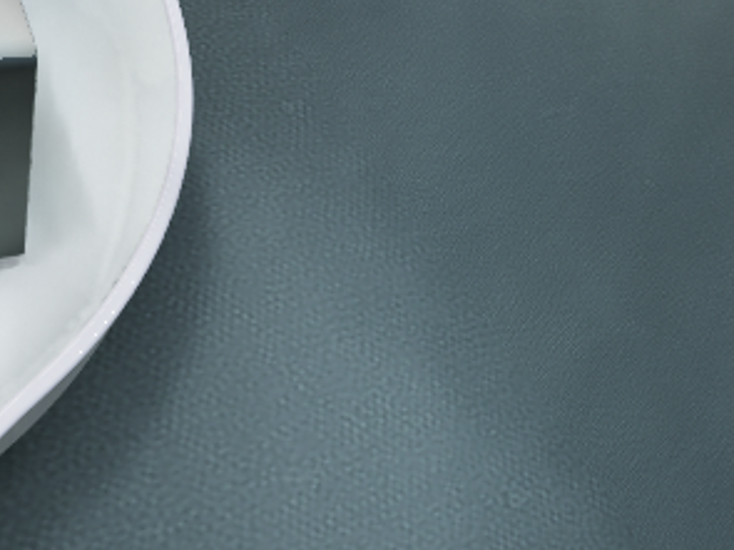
I need to know: is the spot at (630, 372) over 9.3cm from the camera? True or false? Answer: True
Depth comparison between the spot at (376, 46) and the spot at (516, 528): which is farther? Answer: That would be the spot at (376, 46).
If you measured from the camera, would the spot at (533, 354) or the spot at (673, 65) be closer? Answer: The spot at (533, 354) is nearer.
distance from camera to the spot at (416, 133)? Answer: It's about 16.6cm away.
What depth would a depth sensor at the camera report for the spot at (508, 304)? Answer: It's 15.5cm away.
I'd like to know the distance between the spot at (508, 304) and the spot at (533, 354). Answer: Around 0.9cm, point to point.
